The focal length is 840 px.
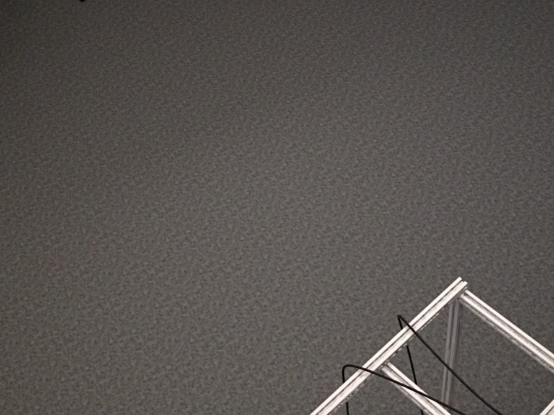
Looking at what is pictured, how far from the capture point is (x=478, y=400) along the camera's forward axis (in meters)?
2.079

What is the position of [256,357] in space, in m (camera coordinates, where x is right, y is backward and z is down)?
(-0.055, -2.225, 0.398)

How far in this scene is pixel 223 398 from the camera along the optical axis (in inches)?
85.06

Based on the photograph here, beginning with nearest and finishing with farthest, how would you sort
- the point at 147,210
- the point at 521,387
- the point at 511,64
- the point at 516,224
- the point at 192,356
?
the point at 521,387
the point at 192,356
the point at 516,224
the point at 147,210
the point at 511,64

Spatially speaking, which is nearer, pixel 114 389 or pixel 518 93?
pixel 114 389

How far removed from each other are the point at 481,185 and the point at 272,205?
632mm

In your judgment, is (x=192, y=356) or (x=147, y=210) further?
(x=147, y=210)

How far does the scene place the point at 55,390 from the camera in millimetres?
2232

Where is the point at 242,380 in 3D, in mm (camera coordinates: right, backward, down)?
(-91, -2187, 454)

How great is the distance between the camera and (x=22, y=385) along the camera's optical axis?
88.72 inches

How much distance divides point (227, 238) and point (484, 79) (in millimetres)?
1025

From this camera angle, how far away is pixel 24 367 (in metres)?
2.287

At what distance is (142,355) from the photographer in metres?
2.267

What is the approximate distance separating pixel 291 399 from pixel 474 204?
0.803 m

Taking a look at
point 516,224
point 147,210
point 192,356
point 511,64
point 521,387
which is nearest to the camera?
point 521,387

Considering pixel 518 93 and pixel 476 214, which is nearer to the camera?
pixel 476 214

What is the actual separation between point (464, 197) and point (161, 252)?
3.003 feet

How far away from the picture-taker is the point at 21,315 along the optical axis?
2393mm

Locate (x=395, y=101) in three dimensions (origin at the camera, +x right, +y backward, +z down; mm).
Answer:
(392, -2755, -351)

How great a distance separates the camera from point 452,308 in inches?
59.90

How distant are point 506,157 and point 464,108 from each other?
0.796 feet

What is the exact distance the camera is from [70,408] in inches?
86.39

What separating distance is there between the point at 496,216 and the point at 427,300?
0.355 metres
